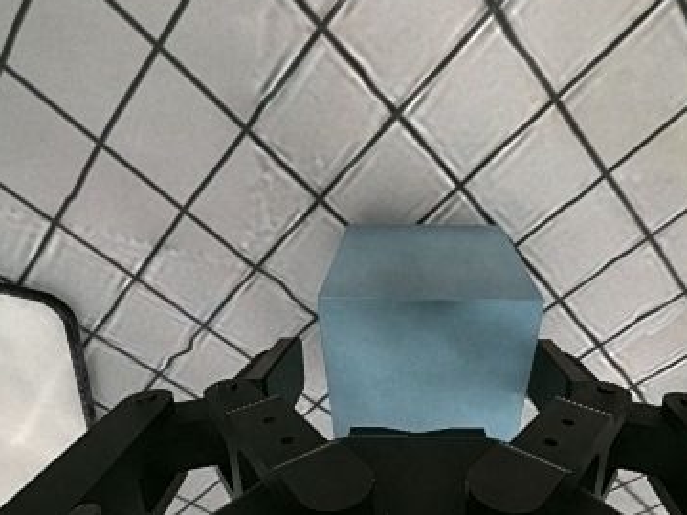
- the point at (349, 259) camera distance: 0.146 m
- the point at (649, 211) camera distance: 0.157 m
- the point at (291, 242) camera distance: 0.192 m
